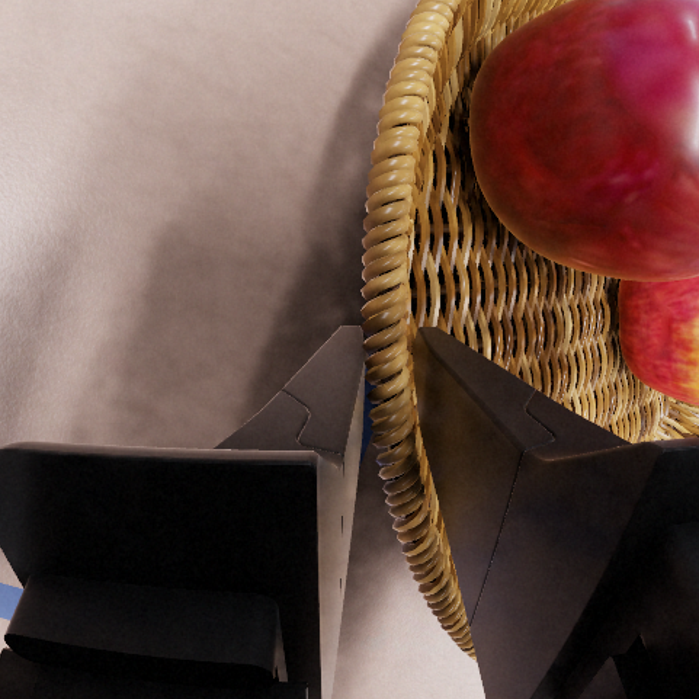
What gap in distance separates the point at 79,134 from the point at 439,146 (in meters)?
0.091

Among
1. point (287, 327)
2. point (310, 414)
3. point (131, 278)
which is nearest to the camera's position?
point (310, 414)

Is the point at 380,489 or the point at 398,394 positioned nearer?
the point at 398,394

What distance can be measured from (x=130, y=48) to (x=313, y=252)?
6.9 cm

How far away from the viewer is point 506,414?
70mm

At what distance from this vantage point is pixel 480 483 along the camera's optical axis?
7.5cm

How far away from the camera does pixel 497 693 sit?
68 millimetres

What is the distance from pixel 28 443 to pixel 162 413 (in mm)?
89

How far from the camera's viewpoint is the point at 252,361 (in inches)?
5.28

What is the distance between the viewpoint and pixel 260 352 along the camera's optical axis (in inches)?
5.32

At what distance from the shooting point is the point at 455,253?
14.9cm

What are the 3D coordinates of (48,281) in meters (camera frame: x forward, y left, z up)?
(0.107, 0.065, 0.015)

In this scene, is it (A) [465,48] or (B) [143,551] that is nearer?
(B) [143,551]

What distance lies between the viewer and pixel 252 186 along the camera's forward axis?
13.1 centimetres

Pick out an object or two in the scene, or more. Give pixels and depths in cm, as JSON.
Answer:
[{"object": "dark red apple", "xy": [582, 147], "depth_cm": 10.1}]

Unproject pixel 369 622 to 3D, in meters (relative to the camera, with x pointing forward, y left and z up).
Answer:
(0.160, -0.007, -0.085)

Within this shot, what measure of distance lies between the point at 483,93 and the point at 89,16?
9.7 centimetres

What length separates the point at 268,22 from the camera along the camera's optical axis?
12.8 centimetres
